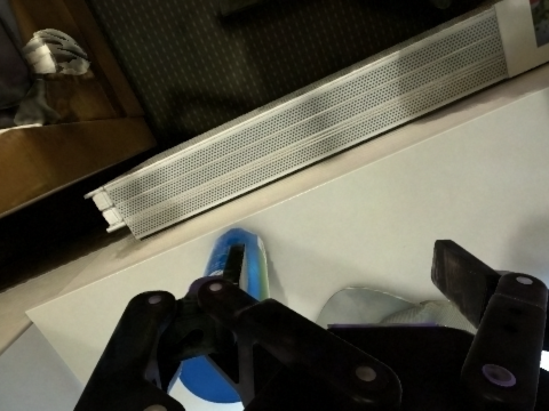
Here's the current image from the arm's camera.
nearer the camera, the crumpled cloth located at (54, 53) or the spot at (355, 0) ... crumpled cloth located at (54, 53)
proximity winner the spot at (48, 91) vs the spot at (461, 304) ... spot at (461, 304)
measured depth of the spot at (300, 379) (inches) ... 2.9
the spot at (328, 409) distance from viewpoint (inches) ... 2.6
